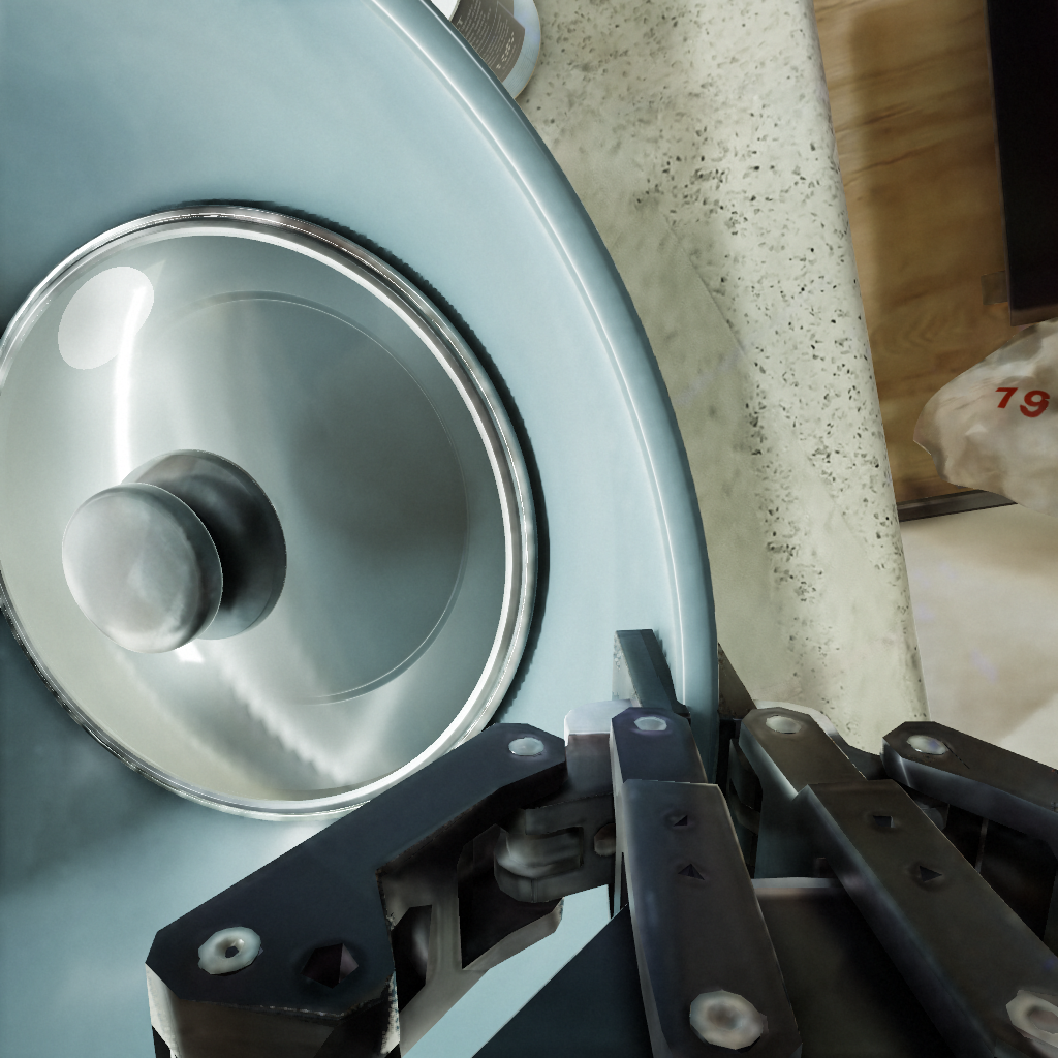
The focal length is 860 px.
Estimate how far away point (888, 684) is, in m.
0.570
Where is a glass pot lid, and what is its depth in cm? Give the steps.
Pixel: (166, 440)
Edges: (269, 210), (269, 820)
Size in pixels = 820 - 210 = 610 px
Actual size ≈ 18.5 cm
Distance = focal length * actual size / size in pixels = 860 * 18.5 / 610 = 26.1 cm
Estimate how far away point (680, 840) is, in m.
0.090
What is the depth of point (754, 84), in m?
0.509
